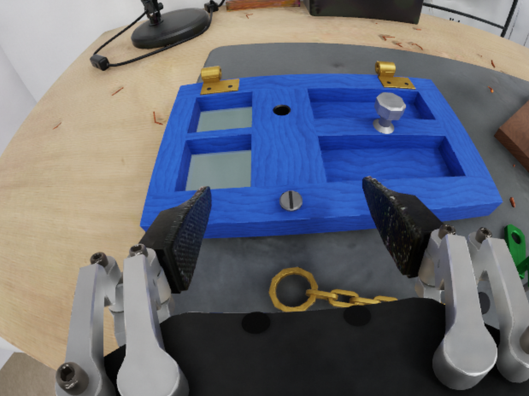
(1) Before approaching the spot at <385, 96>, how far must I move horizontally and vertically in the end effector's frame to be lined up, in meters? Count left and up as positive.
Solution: [-0.079, 0.046]
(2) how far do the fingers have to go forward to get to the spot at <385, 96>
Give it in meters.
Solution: 0.067
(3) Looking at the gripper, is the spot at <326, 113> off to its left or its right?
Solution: right
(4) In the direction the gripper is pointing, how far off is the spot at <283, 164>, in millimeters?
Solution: 48
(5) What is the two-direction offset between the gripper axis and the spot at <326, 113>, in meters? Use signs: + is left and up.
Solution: [-0.043, 0.023]
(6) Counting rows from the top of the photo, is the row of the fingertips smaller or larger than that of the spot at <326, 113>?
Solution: larger
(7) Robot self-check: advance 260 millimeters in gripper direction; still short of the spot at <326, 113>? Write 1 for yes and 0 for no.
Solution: 0
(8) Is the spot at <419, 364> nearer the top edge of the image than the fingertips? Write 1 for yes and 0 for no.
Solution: 0
